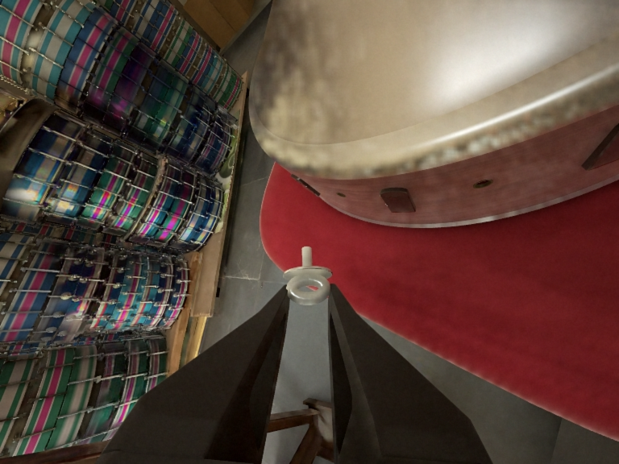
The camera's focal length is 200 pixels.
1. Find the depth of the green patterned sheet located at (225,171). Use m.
Looks like 1.252 meters.
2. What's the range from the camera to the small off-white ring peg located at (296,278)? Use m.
The small off-white ring peg located at (296,278) sits about 0.105 meters away.
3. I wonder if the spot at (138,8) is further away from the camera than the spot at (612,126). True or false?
True
